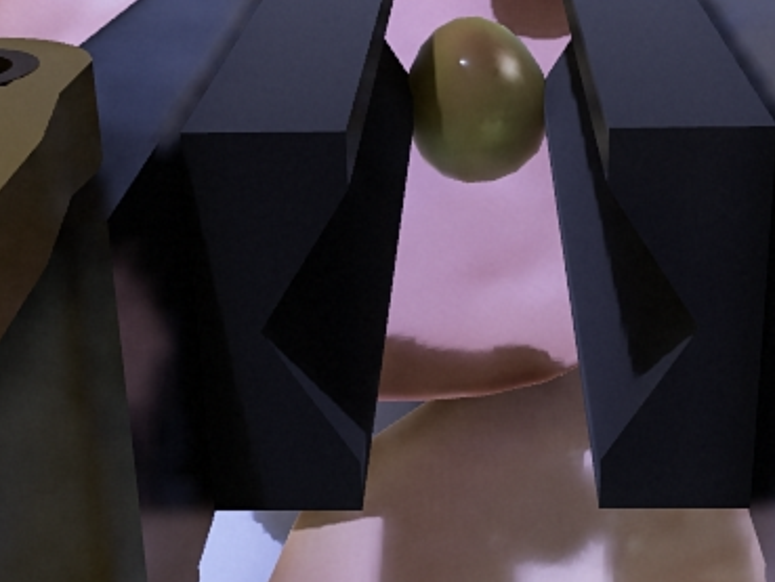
the olive @ <465, 93> est. width ... 1 cm
